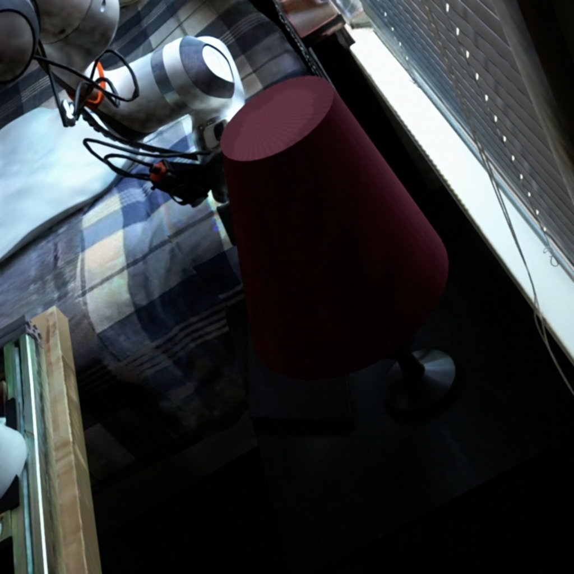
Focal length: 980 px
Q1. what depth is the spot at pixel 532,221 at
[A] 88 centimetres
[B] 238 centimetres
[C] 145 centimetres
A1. [A]

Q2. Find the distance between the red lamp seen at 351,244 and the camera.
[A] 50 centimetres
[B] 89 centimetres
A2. [B]

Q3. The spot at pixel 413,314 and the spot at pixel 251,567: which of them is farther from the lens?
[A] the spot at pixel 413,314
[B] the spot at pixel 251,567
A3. [B]

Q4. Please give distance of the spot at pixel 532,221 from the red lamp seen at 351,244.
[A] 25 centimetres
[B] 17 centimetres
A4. [B]

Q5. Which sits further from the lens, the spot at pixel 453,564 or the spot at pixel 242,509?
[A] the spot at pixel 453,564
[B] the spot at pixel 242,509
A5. [B]

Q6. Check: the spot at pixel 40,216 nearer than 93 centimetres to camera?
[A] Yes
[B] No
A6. [B]

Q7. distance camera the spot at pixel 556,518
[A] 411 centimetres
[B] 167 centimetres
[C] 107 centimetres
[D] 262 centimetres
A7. [B]

